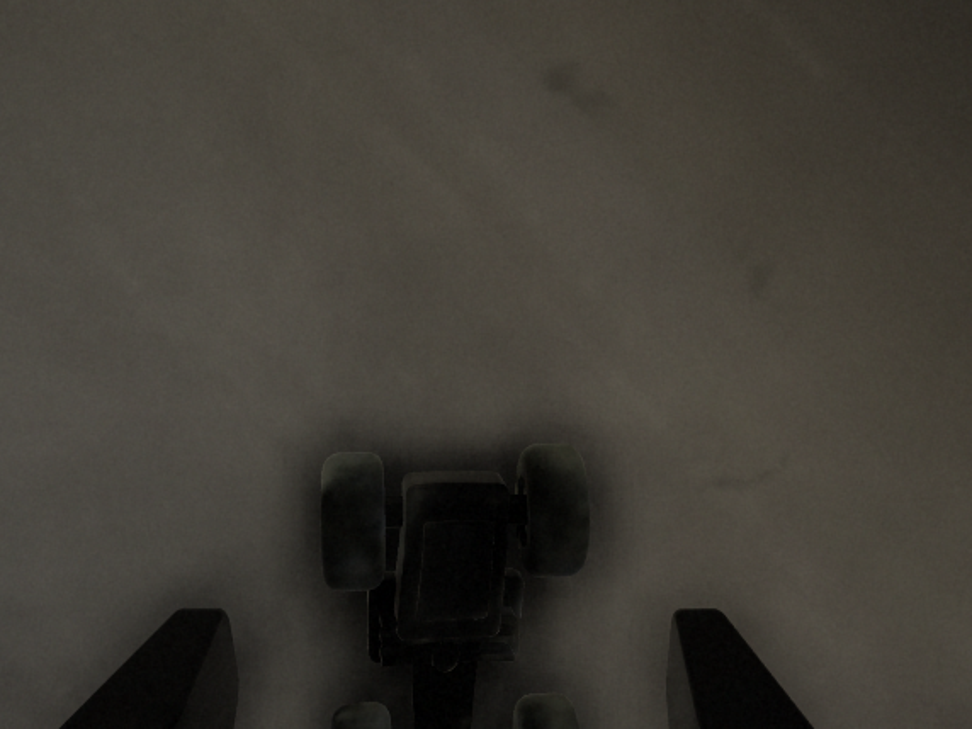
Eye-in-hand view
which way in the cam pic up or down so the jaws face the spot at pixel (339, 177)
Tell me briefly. Looks like up.
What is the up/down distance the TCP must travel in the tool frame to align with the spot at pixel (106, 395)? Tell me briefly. Around 13 millimeters up, I think.
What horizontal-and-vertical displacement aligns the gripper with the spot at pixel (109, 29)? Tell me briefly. That's 34 millimeters left and 45 millimeters up.
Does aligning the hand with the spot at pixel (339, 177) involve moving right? No
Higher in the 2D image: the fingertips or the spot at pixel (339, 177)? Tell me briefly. In the 2D image, the spot at pixel (339, 177) appears higher than the fingertips.
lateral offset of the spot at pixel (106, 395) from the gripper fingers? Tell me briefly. For the spot at pixel (106, 395): 35 millimeters left.
